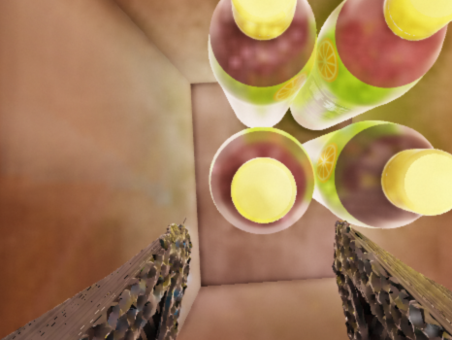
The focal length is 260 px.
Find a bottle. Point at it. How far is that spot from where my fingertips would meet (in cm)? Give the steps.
Where the fingertips would meet: at (260, 237), depth ≈ 9.8 cm
Bottle: at (266, 95), depth ≈ 16.9 cm
Ahead = object depth - fingertip depth = 16.9 - 9.8 = 7.1 cm
Right of the fingertips ≈ 0.6 cm
Down from the fingertips ≈ -7.4 cm
Distance = sqrt(ahead^2 + right^2 + down^2) = sqrt(7.1^2 + 0.6^2 + (-7.4)^2) = 10.3 cm
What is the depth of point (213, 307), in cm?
31.6
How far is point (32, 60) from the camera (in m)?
0.108
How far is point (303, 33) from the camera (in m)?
0.141
